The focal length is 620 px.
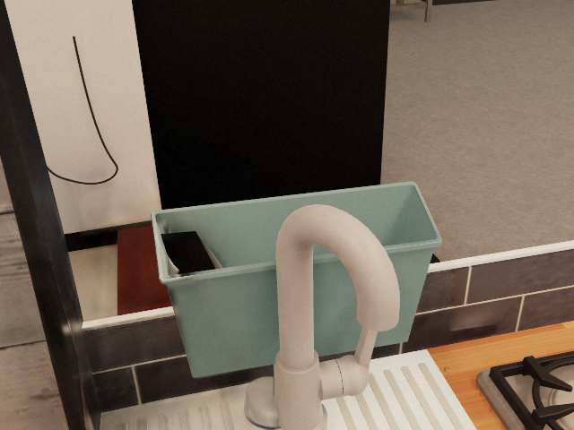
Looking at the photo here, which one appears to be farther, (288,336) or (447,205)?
(447,205)

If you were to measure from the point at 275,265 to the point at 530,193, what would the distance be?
1.701 meters

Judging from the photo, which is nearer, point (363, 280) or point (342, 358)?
point (363, 280)

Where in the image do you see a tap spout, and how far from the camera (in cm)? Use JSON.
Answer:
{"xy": [294, 242], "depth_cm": 41.7}

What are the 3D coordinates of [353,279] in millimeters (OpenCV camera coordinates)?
(41, 39, 382)

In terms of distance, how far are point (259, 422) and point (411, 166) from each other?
1.741m

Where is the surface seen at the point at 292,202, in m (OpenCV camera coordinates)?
(0.005, -0.011, 0.506)

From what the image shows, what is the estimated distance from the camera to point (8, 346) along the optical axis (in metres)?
0.466

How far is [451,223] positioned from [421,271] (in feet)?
4.506

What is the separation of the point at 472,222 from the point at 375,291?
153.6cm

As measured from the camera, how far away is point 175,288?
0.457m

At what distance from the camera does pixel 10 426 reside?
0.504 meters

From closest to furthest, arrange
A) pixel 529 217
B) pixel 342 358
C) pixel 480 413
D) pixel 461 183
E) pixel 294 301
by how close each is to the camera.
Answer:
pixel 294 301
pixel 342 358
pixel 480 413
pixel 529 217
pixel 461 183

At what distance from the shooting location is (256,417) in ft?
1.705

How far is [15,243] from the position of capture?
42.7cm

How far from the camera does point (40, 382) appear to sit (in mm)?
490

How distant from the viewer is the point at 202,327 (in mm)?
488

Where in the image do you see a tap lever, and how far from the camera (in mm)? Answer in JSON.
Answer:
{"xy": [359, 372], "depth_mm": 503}

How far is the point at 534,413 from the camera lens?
513mm
